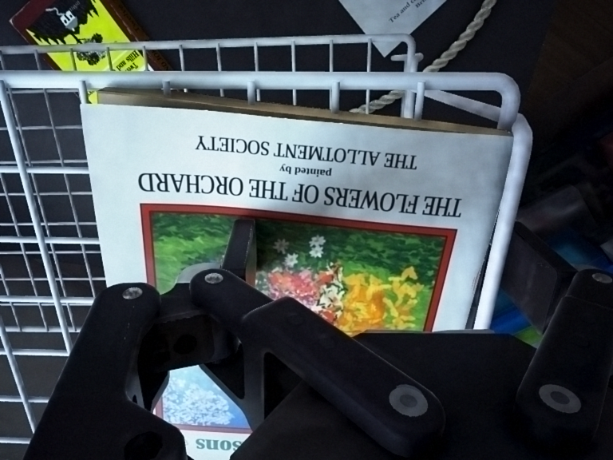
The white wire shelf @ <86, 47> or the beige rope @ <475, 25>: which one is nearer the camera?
It's the white wire shelf.

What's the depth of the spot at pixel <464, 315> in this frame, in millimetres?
Estimated at 165 millimetres.

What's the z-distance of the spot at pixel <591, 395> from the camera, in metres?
0.073 metres, roughly.

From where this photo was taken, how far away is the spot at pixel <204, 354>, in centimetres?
Maybe 11.1 centimetres.

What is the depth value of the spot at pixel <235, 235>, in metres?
It's 0.138 metres away.

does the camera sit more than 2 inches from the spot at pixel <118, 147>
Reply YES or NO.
YES

